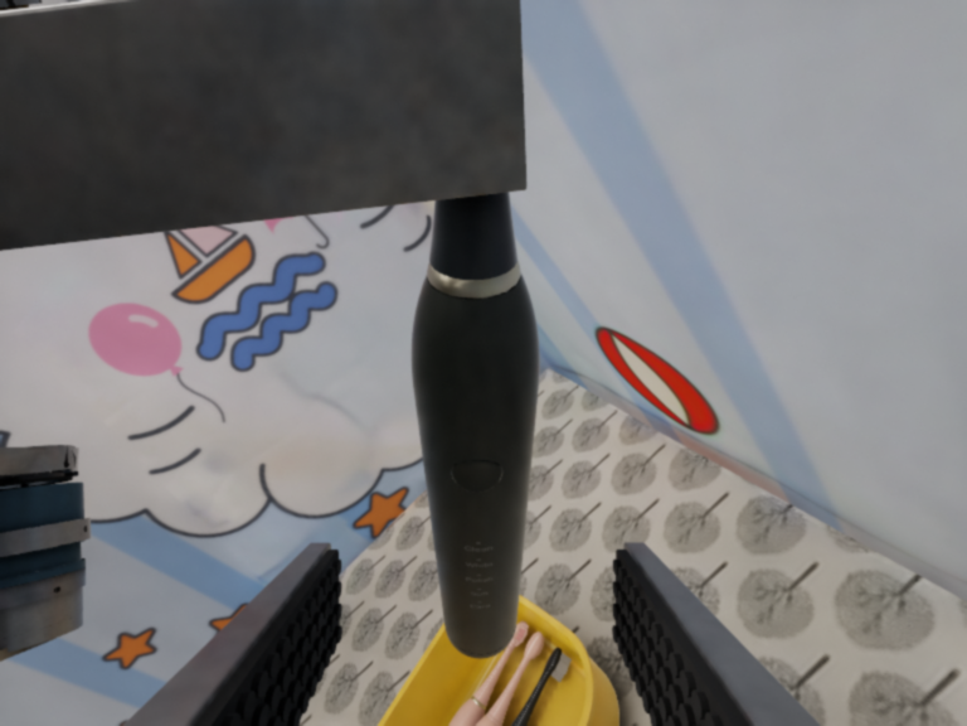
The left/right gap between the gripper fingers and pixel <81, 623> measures 0.30 m to the left.
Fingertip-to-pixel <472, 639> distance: 0.05 m.
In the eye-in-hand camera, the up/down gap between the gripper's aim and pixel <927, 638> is 0.13 m down.
